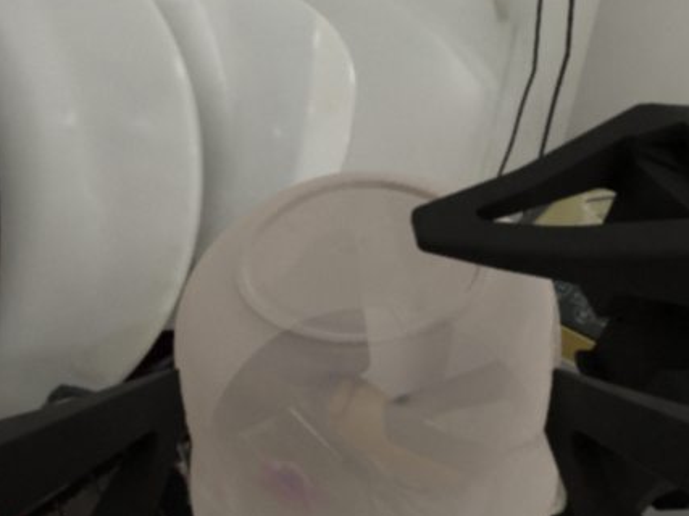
Q: hey which is further back, the surface at (165, 382) or the surface at (462, 186)
Answer in a sentence.
A: My answer is the surface at (462, 186).
Q: From where this photo was taken, how far away is the surface at (559, 250)? Roughly is fine. Tell me briefly.
A: About 9 cm.
Q: Determine the additional camera distance of the surface at (367, 74) over the surface at (294, 86). Roughly is fine. Tell me briefly.
A: 42 cm farther.
Q: Find the distance between the surface at (165, 382) and the surface at (559, 250). Roughly is fine. Answer in a sentence.
A: They're about 9 cm apart.
Q: closest to cam between the surface at (662, 234) and the surface at (449, 16)? Tell me briefly.
A: Looks like the surface at (662, 234).
Q: Compute the norm of the vector from the surface at (449, 16) to the surface at (367, 74). Roughly is fine. Tell me briefly.
A: Just about 20 cm.
Q: Tell me how far it is between the surface at (462, 186) and the surface at (662, 234). Roughly is fine. Tell me briefly.
A: Roughly 89 cm in a straight line.
